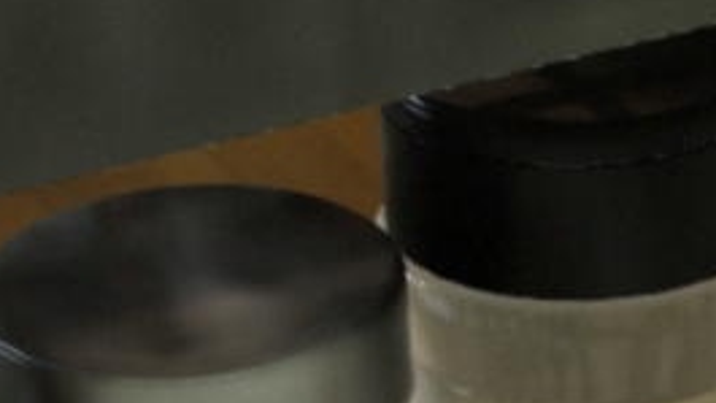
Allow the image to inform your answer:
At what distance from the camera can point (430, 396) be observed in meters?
0.45

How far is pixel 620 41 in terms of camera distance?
41.5 cm

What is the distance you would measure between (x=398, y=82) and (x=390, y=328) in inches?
1.21

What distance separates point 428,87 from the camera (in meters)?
0.41

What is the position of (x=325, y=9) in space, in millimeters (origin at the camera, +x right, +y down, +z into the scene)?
(-3, -18, 400)

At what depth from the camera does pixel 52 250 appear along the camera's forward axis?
440 mm

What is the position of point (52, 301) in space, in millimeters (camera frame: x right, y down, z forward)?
(-30, 10, 429)

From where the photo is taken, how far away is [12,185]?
0.39 meters

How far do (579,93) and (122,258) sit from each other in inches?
1.93

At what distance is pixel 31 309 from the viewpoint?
16.85 inches

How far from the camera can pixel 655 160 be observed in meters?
0.43

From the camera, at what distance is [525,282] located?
0.44 meters

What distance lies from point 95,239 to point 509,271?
0.04 metres

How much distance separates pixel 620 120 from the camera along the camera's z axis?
1.409ft

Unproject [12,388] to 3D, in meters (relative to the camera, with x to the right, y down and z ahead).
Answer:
(-0.034, 0.018, 0.422)
